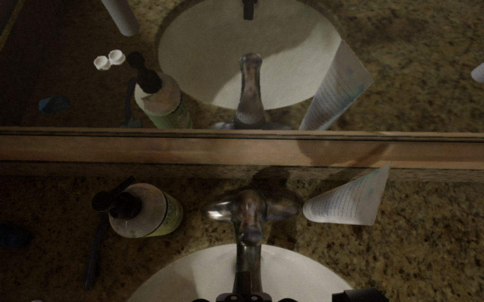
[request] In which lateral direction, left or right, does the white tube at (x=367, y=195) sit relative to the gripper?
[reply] Easy: right.
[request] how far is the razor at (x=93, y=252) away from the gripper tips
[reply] That's about 27.5 cm.
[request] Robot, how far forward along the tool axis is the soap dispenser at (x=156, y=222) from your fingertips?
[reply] About 7.9 cm, forward only.
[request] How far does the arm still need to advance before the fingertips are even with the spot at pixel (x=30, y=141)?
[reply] Still 8.0 cm.
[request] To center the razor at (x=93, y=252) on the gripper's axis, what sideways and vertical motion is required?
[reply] Move the gripper 22.1 cm left and 2.9 cm down.
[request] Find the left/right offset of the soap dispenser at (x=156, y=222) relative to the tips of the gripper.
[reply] About 10.0 cm left.
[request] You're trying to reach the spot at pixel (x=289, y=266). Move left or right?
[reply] The answer is right.
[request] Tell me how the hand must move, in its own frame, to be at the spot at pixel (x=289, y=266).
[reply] In the end effector's own frame, reaching the spot at pixel (x=289, y=266) takes a move of 9.7 cm right, 10.7 cm down and 30.3 cm forward.
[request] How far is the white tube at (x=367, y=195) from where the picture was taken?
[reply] About 21.0 cm.
